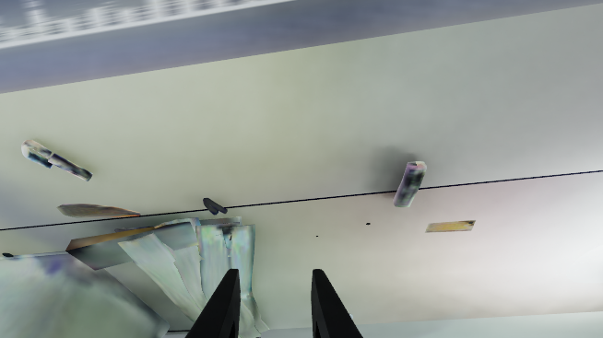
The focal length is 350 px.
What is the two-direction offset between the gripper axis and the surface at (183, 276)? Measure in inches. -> Move the gripper 2.1 in left and 2.5 in down.
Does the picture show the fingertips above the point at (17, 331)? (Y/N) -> Y.
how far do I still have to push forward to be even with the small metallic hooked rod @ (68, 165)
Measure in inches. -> 1.5 in forward.
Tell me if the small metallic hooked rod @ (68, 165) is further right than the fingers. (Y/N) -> N
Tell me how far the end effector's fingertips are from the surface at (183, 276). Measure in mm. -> It's 99 mm.
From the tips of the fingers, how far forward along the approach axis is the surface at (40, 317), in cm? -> Roughly 3.5 cm ahead of the tips.
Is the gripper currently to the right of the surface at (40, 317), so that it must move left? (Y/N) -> Y
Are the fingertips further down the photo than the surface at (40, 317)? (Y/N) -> N.
